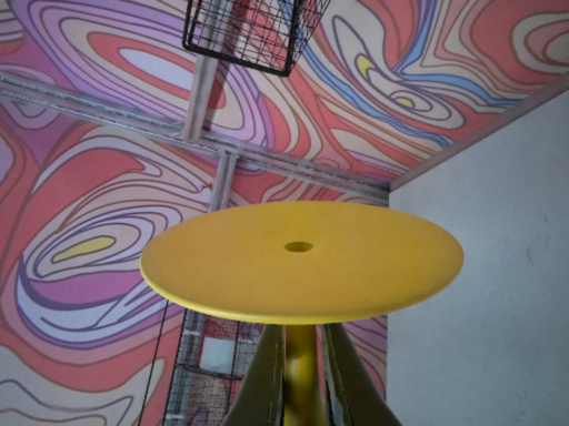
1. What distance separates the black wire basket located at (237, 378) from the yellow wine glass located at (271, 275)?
18.1 inches
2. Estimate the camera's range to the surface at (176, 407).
22.2 inches
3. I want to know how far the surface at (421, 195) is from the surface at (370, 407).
26.5 inches
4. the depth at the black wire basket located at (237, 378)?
18.8 inches
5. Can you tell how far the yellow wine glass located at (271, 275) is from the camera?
2.8 inches
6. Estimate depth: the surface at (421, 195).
27.1 inches
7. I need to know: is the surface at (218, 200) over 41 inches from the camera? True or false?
False
